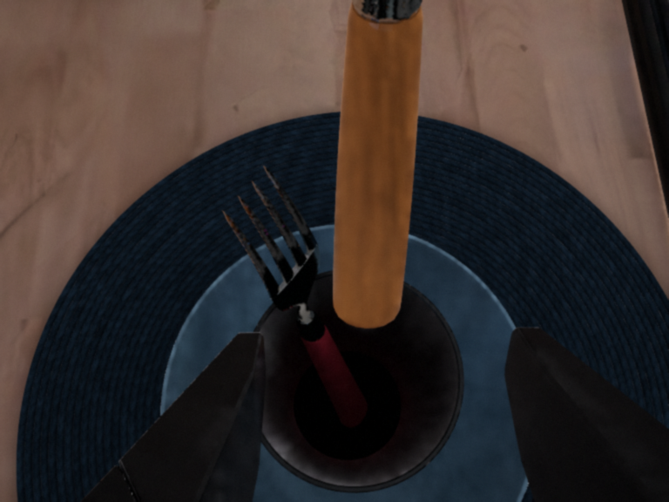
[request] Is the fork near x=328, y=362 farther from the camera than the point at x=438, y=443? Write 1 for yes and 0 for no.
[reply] 1
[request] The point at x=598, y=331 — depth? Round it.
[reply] about 14 in
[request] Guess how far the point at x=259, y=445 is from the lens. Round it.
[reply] about 4 in
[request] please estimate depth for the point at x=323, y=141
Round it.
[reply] about 15 in
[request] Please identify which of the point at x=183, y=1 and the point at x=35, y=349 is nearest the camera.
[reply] the point at x=35, y=349
